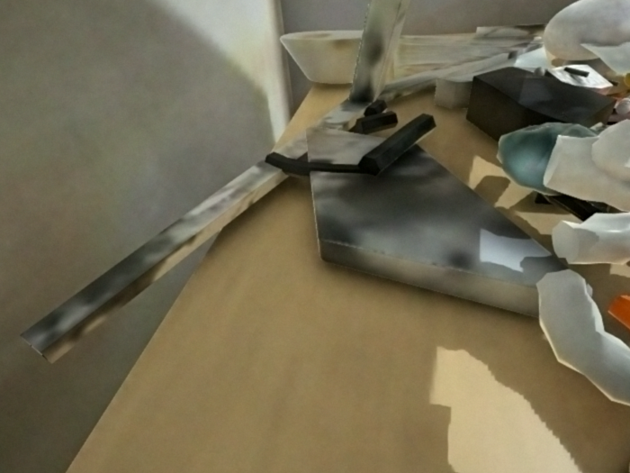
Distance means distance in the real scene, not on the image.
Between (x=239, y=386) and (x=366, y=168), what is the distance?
104 mm

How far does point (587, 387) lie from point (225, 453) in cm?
9.3

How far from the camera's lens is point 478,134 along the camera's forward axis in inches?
8.09

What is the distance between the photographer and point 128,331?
0.26 m

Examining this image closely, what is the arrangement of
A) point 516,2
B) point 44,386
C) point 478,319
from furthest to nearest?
point 516,2 > point 44,386 > point 478,319

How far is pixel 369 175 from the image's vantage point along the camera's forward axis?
15.8cm

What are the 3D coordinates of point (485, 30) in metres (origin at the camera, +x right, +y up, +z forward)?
(0.190, 0.230, 0.377)

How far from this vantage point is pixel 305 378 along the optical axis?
99 mm

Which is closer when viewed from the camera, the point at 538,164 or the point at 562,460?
the point at 562,460

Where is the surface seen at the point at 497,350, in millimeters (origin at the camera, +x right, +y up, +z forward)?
(52, -33, 100)

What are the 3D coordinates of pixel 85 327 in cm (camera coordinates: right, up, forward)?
(-7.1, -2.8, 11.0)

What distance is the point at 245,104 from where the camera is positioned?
0.44 m

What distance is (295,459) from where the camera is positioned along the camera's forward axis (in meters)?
0.08

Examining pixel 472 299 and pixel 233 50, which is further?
pixel 233 50

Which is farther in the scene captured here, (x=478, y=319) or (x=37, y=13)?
(x=37, y=13)

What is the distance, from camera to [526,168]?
0.11 metres

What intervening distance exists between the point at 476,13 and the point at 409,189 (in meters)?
0.52

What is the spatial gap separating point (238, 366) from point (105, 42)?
232 mm

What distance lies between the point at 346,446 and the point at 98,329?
214mm

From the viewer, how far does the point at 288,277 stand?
12.9 centimetres

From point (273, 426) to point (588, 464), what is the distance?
7.2 cm

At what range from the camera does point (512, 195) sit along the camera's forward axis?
0.510ft

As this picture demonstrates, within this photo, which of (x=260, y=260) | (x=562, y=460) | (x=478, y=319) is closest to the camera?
(x=562, y=460)
